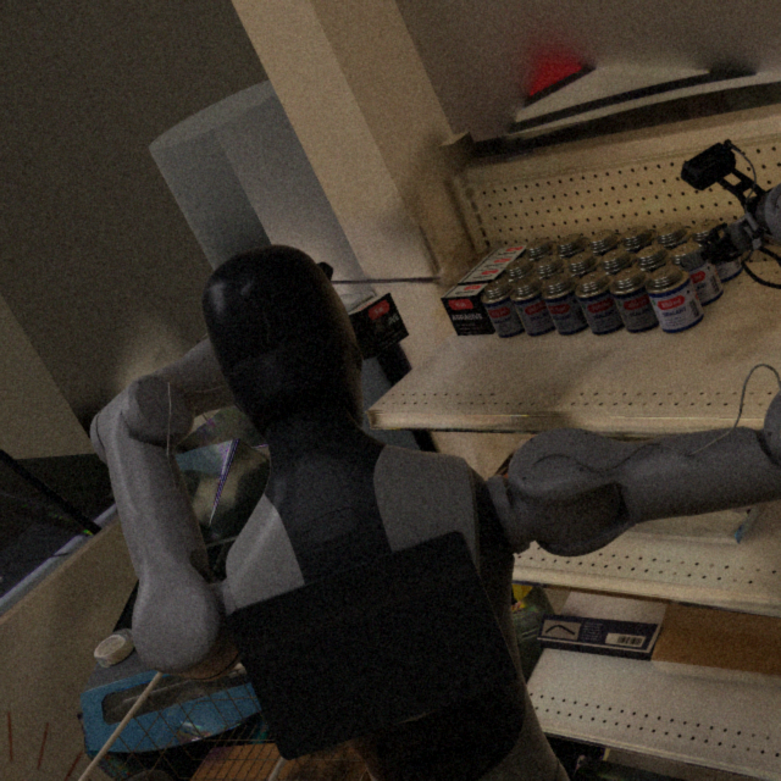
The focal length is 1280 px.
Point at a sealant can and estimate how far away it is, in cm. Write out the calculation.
Pixel: (681, 295)
Endpoints: (668, 284), (686, 331)
Size in the image = sqrt((686 - 668)^2 + (331 - 284)^2) = 50 px
Real size ≈ 7.9 cm
Distance from the camera = focal length * real size / size in the image = 1280 * 7.9 / 50 = 202.2 cm
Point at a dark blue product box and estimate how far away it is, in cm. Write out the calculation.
Pixel: (559, 627)
Endpoints: (596, 653), (600, 618)
Size in the image = sqrt((600 - 596)^2 + (653 - 618)^2) = 35 px
Real size ≈ 6.6 cm
Distance from the camera = focal length * real size / size in the image = 1280 * 6.6 / 35 = 241.4 cm
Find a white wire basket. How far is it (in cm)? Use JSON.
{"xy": [97, 758], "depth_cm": 210.9}
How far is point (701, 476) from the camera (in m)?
1.402
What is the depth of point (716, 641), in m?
2.230
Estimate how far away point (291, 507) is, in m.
1.427
